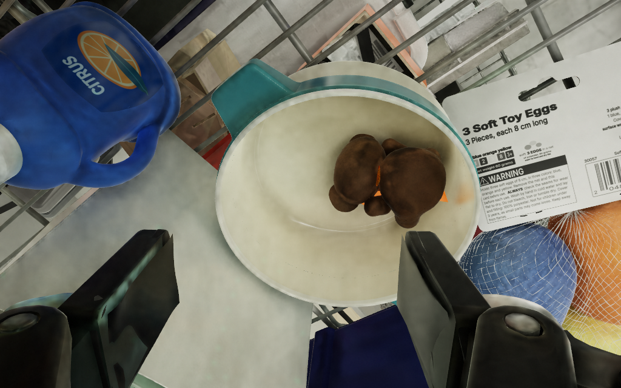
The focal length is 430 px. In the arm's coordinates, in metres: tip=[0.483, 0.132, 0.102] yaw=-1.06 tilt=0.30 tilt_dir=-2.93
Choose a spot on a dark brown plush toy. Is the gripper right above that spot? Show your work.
Dark brown plush toy: pixel (411, 189)
Spot straight below the gripper: (322, 86)
Error right in the picture ≈ 0.047 m
Error up in the picture ≈ -0.040 m
Picture right, in the arm's axes = (cos(yaw), sin(yaw)) = (cos(-1.06), sin(-1.06)) = (0.489, -0.872)
Picture up, in the arm's axes = (-sin(yaw), cos(yaw)) = (0.872, 0.489)
Move = error right * picture right + error up * picture up = 0.047 * (0.489, -0.872) + (-0.040) * (0.872, 0.489) = (-0.012, -0.061) m
New position = tip + move = (0.483, 0.132) + (-0.012, -0.061) = (0.471, 0.071) m
Length of the move = sqrt((-0.012)^2 + (-0.061)^2) = 0.062 m
Lined up (within 0.02 m)? 0.062 >= 0.02, so no
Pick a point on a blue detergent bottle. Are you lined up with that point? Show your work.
Blue detergent bottle: pixel (80, 62)
Spot straight below the gripper: (322, 86)
Error right in the picture ≈ -0.095 m
Error up in the picture ≈ 0.027 m
Picture right, in the arm's axes = (cos(yaw), sin(yaw)) = (cos(-1.06), sin(-1.06)) = (0.489, -0.872)
Picture up, in the arm's axes = (-sin(yaw), cos(yaw)) = (0.872, 0.489)
Move = error right * picture right + error up * picture up = -0.095 * (0.489, -0.872) + 0.027 * (0.872, 0.489) = (-0.023, 0.096) m
New position = tip + move = (0.483, 0.132) + (-0.023, 0.096) = (0.460, 0.228) m
Length of the move = sqrt((-0.023)^2 + 0.096^2) = 0.099 m
Lined up (within 0.02 m)? 0.099 >= 0.02, so no
